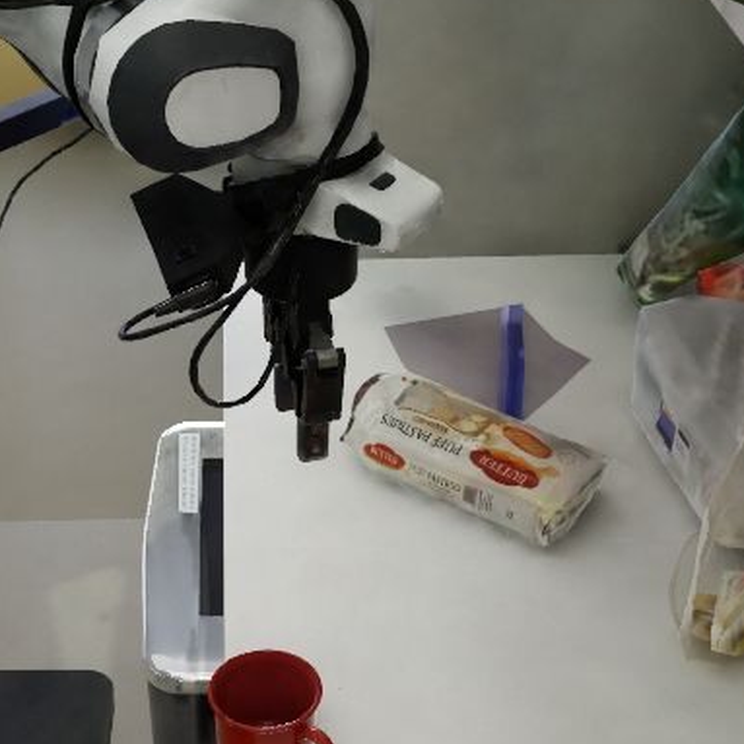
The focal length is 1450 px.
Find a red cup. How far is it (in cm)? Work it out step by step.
Position in the image: (255, 729)
Edges: (216, 730), (316, 709)
Apparent size = √((316 − 216)² + (730 − 709)²) = 102 px
Actual size ≈ 8.5 cm
Distance from the camera = focal length × actual size ÷ apparent size = 1450 × 8.5 ÷ 102 = 120.8 cm
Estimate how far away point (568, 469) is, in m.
1.424
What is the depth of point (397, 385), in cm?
150.7
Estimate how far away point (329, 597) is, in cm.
137.2
